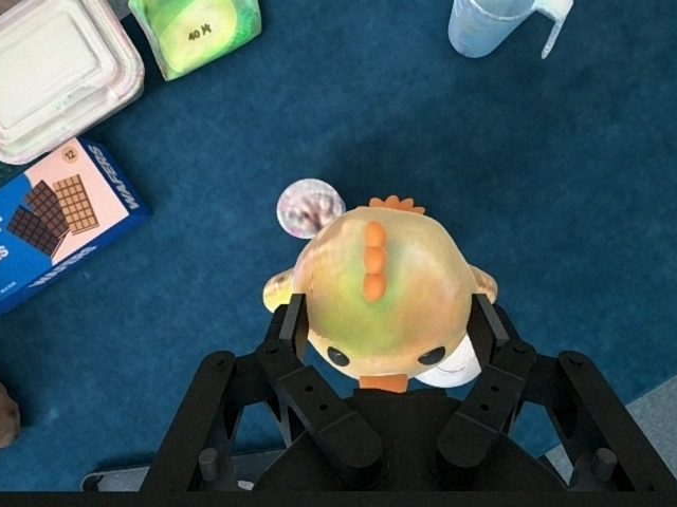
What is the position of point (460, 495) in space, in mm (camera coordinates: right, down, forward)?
(10, 19, 29)

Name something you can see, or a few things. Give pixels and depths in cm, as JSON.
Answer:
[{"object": "yellow toy chick", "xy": [391, 251], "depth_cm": 15.6}]

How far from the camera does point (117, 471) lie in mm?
476

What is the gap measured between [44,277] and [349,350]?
17.04 inches

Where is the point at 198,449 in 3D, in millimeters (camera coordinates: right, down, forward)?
(-38, 55, 109)

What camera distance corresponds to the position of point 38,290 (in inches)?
18.96

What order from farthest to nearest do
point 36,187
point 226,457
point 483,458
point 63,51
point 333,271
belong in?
point 36,187 > point 63,51 > point 333,271 > point 226,457 > point 483,458

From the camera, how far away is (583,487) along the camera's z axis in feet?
0.328

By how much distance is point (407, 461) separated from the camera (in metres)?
0.103

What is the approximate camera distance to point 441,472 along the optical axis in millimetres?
97

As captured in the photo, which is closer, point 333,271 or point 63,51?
point 333,271

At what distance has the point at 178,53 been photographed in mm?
412

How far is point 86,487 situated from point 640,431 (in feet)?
1.937

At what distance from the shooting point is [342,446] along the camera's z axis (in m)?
0.099

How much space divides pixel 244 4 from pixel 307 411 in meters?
0.437

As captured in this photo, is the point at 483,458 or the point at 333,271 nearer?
the point at 483,458

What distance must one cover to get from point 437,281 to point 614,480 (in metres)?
0.082

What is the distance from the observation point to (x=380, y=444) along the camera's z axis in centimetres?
9.9
